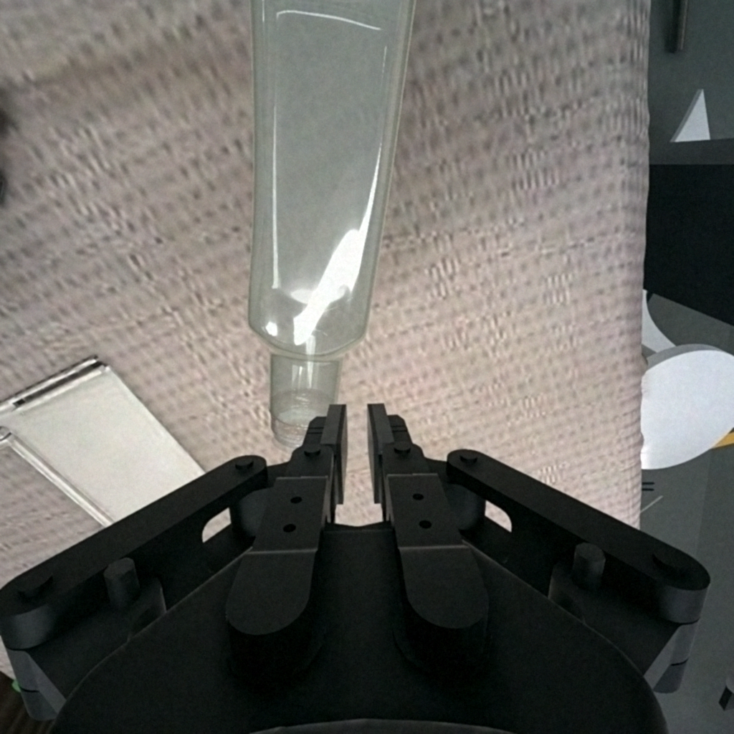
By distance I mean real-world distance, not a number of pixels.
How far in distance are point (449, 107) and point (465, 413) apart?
18.4cm

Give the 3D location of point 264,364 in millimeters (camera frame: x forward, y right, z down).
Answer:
(248, -65, -2)

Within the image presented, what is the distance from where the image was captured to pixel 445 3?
0.569ft

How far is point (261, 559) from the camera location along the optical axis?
6.5 cm

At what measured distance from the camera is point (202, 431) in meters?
0.268

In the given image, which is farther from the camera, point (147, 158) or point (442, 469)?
point (147, 158)

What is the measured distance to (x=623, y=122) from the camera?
20.0 centimetres

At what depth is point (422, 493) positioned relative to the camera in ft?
0.283

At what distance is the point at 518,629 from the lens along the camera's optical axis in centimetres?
6.1

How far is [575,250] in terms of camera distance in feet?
0.748

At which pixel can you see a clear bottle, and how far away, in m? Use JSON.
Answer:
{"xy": [308, 196], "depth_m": 0.150}

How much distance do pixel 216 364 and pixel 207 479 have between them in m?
0.157

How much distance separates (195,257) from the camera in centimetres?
21.6

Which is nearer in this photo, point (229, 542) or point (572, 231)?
point (229, 542)

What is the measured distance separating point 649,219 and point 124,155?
51.6 centimetres

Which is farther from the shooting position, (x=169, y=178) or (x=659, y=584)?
(x=169, y=178)

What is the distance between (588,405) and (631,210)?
0.427 ft

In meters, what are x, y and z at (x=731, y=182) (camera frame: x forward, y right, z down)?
(0.346, 0.322, -0.163)
